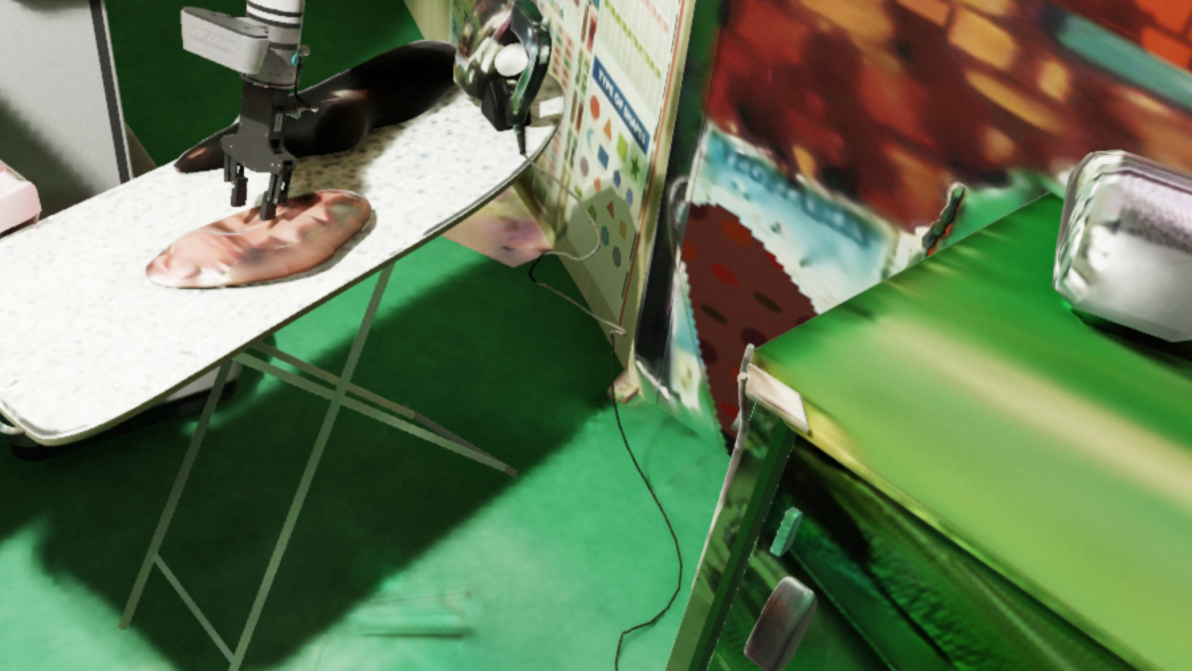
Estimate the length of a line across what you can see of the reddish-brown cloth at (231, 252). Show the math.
Physical size ≈ 26.0 cm
Opposite edges: (147, 275), (371, 215)
Size in pixels = √((371 - 147)² + (275 - 215)²) = 232 px
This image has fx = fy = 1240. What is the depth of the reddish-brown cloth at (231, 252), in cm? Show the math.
Distance from the camera = focal length · physical size / size in pixels = 1240 · 26.0 / 232 = 139.0 cm
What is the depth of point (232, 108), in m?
2.745
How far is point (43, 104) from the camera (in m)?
1.777
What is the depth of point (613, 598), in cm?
206.5
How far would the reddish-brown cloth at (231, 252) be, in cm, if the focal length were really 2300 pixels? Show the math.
Distance from the camera = focal length · physical size / size in pixels = 2300 · 26.0 / 232 = 257.8 cm
